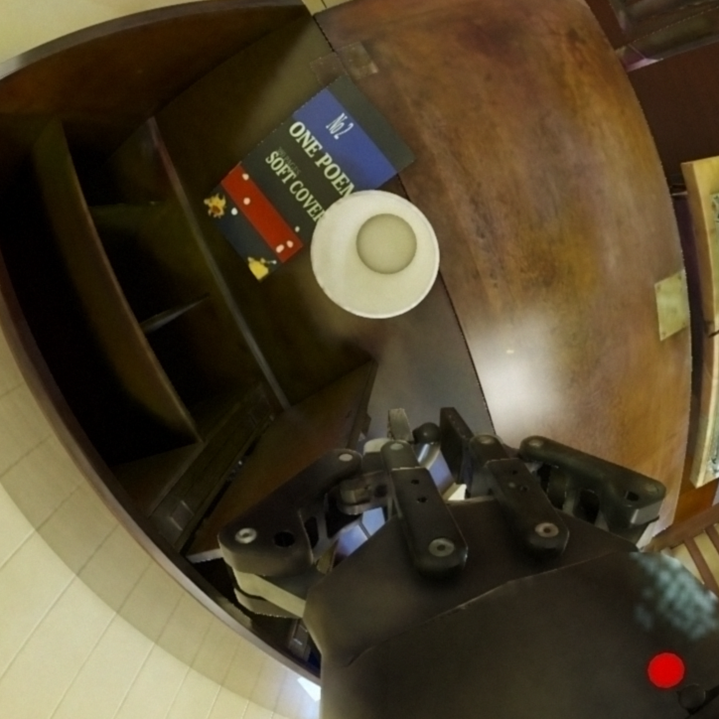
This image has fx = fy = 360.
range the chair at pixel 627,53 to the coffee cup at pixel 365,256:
65.5 centimeters
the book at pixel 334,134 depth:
27.4 centimeters
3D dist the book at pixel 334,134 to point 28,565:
60.4 centimeters
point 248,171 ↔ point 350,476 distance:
30.6 centimeters
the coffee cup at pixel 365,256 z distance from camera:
33.8 centimeters
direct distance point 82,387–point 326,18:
47.3 centimeters
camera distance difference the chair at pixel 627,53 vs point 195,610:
10.9 centimeters
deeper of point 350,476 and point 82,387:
Point 82,387
